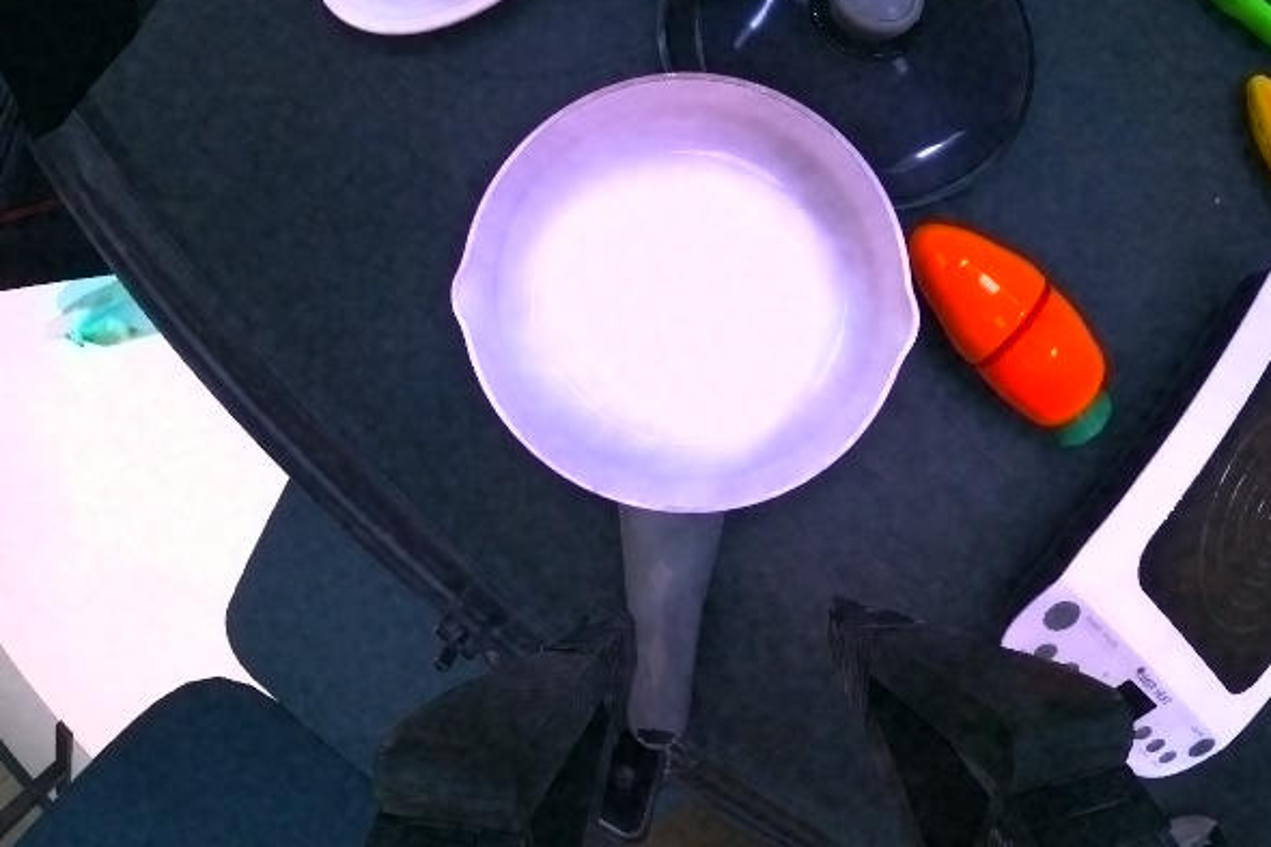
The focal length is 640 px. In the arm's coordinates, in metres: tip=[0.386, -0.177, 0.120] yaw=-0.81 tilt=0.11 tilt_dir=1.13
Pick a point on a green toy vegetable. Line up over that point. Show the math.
Green toy vegetable: at (1235, 1)
Spot straight below the gripper: (728, 520)
Error right in the picture ≈ 0.197 m
Error up in the picture ≈ 0.197 m
Picture right, in the arm's axes = (cos(yaw), sin(yaw)) = (cos(-0.81), sin(-0.81)) = (0.689, -0.724)
Picture up, in the arm's axes = (-sin(yaw), cos(yaw)) = (0.724, 0.689)
Move = error right × picture right + error up × picture up = 0.197 × (0.689, -0.724) + 0.197 × (0.724, 0.689) = (0.278, -0.007) m
Goal = tip + move = (0.386, -0.177) + (0.278, -0.007) = (0.664, -0.184) m
Length of the move = √(0.278² + (-0.007)²) = 0.278 m
Lined up before the move (within 0.02 m)? 0.278 ≥ 0.02, so no
